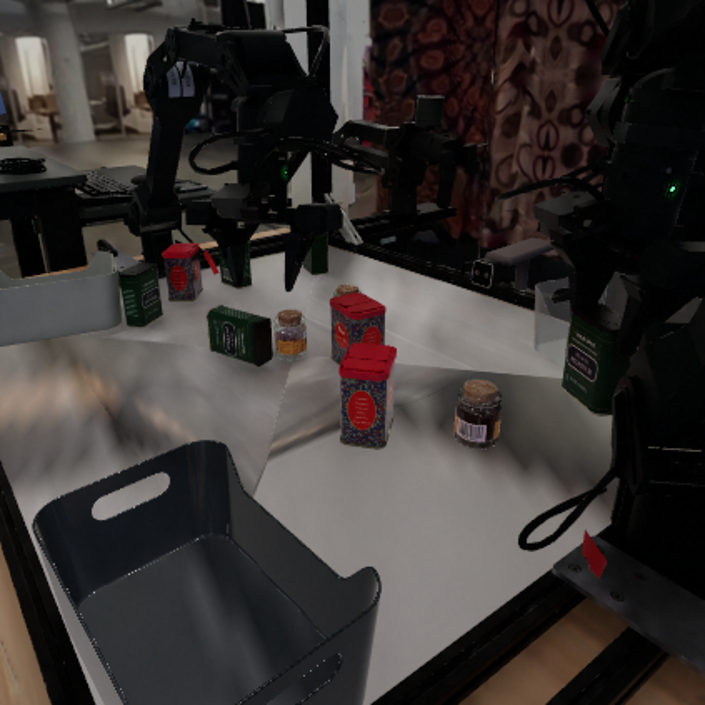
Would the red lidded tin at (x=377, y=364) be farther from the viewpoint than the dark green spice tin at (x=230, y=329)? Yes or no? No
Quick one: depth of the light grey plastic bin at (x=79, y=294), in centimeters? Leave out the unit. 79.5
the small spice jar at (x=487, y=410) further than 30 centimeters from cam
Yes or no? Yes
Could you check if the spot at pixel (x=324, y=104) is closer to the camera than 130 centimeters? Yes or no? Yes
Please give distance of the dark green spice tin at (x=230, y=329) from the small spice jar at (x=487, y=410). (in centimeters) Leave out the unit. 33.0
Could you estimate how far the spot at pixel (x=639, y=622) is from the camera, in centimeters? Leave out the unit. 38.1
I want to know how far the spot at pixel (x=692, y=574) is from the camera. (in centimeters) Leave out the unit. 41.6
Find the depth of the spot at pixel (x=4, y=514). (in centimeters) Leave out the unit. 46.8
